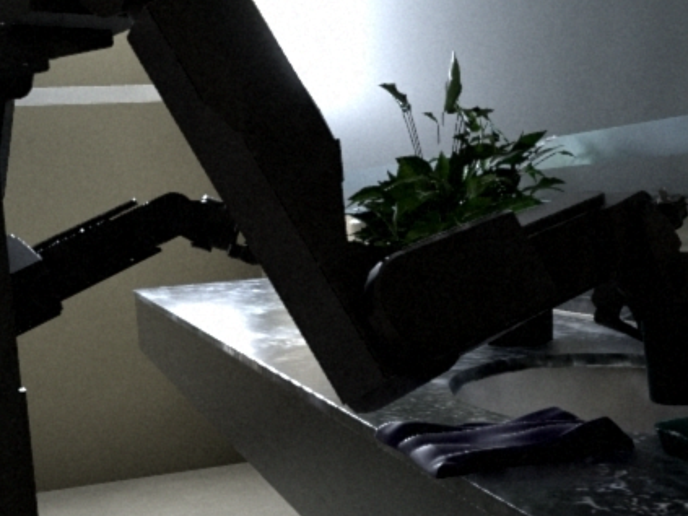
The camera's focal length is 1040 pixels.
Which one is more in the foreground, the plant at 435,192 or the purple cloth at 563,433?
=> Comparing the plant at 435,192 with the purple cloth at 563,433, the nearer to the camera is the purple cloth.
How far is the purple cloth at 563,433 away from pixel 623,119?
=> Going straight from the purple cloth at 563,433 to pixel 623,119 covers 2.6 feet.
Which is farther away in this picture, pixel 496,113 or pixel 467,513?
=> Of pixel 496,113 and pixel 467,513, the more remote from the camera is pixel 496,113.
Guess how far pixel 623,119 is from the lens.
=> In this image, the depth of pixel 623,119 is roughly 5.1 feet.
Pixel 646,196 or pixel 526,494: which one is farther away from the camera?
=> For pixel 646,196 versus pixel 526,494, the deeper object is pixel 646,196.
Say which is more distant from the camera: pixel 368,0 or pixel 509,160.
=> Depth comparison of pixel 368,0 and pixel 509,160: the farther is pixel 368,0.
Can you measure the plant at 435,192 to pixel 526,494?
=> From the plant at 435,192 to pixel 526,494 it is 2.9 feet.
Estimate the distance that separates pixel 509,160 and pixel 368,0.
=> Taking depth into account, pixel 509,160 and pixel 368,0 are 3.3 feet apart.
